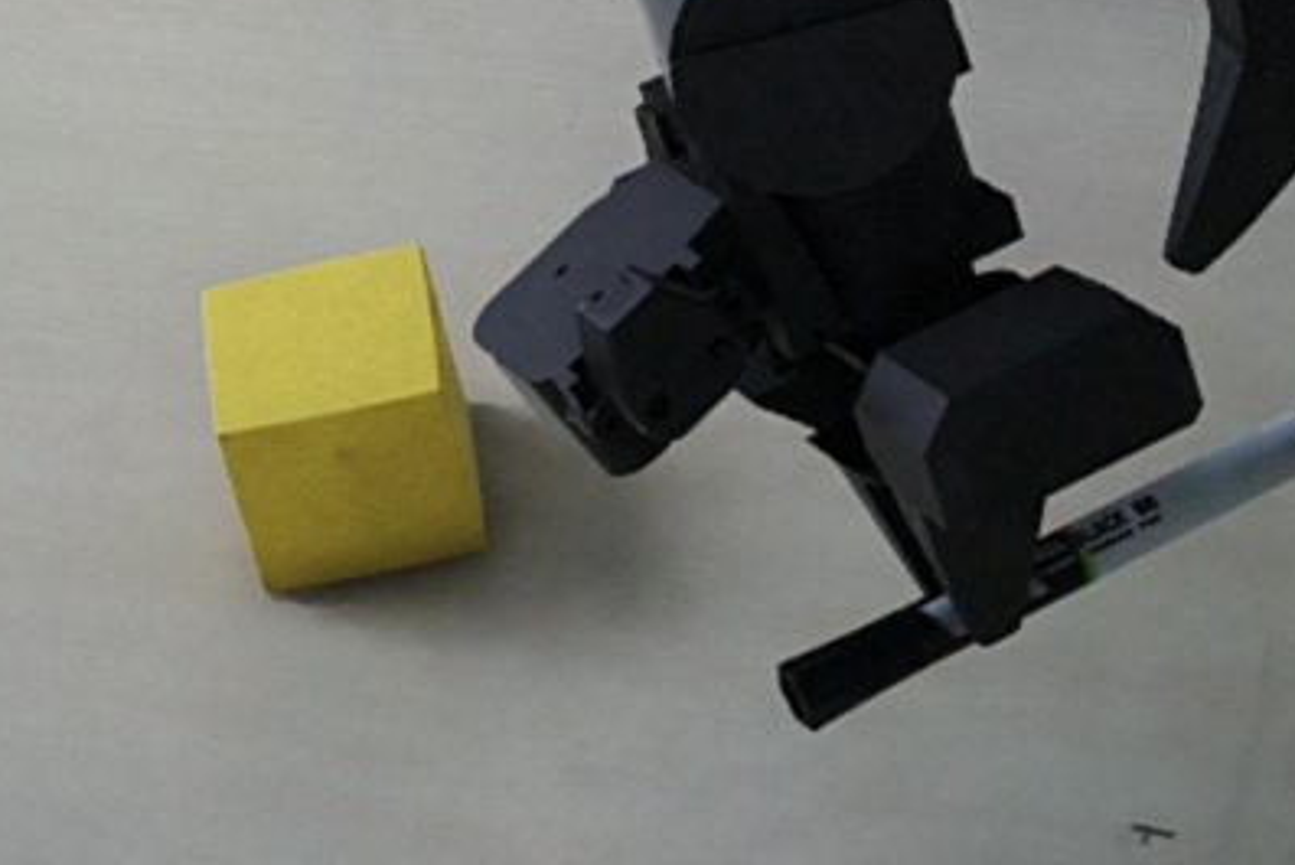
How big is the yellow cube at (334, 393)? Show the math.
Actual size ≈ 8.4 cm
Endpoints: (307, 265), (373, 573)
Size in the image = sqrt((373 - 307)^2 + (573 - 265)^2) = 315 px
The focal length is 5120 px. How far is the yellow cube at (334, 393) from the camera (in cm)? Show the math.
Depth = focal length * actual size / size in the image = 5120 * 8.4 / 315 = 136.5 cm
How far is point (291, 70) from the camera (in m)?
1.52
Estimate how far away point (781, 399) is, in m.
1.14
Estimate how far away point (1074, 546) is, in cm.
115.7
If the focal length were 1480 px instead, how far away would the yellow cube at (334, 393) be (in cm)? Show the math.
Depth = focal length * actual size / size in the image = 1480 * 8.4 / 315 = 39.5 cm
